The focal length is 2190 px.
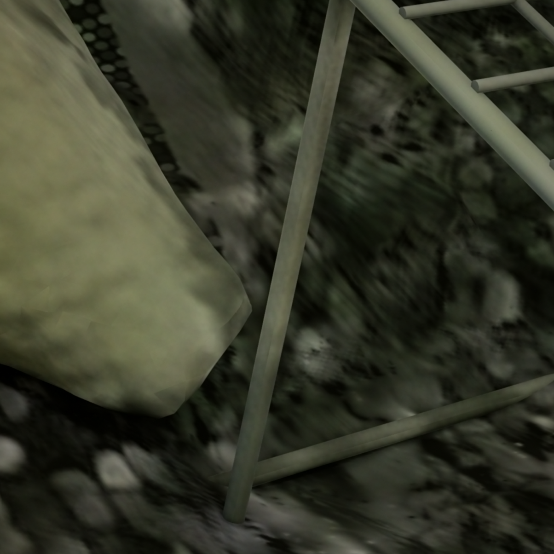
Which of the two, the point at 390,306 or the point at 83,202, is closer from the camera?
the point at 83,202

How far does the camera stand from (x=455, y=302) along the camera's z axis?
2.196ft

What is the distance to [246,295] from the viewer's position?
563mm

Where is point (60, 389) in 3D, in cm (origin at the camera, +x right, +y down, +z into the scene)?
(-5.7, 3.0, 58.0)

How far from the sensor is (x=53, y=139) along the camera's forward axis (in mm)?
555

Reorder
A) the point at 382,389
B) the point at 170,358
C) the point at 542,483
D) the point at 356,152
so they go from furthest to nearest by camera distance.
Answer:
1. the point at 356,152
2. the point at 382,389
3. the point at 542,483
4. the point at 170,358

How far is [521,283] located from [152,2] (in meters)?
0.185

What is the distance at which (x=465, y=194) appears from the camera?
0.701 metres

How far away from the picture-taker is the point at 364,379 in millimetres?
641

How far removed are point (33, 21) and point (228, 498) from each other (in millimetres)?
150

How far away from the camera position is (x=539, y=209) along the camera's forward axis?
69.5 cm

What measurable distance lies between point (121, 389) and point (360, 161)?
188mm

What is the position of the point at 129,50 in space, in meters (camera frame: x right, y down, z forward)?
(-0.051, -0.078, 0.757)

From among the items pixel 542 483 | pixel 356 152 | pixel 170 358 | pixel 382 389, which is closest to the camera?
pixel 170 358

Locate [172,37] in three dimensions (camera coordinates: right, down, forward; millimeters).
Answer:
(-36, -83, 763)

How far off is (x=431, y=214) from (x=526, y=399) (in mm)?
82

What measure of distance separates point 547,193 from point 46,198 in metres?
0.178

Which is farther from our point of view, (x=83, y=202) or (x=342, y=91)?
(x=342, y=91)

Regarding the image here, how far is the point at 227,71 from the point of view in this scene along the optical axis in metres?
0.750

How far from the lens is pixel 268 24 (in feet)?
2.521

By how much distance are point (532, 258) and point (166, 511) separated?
0.594ft

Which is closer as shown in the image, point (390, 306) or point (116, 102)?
point (116, 102)

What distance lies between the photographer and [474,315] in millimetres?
666
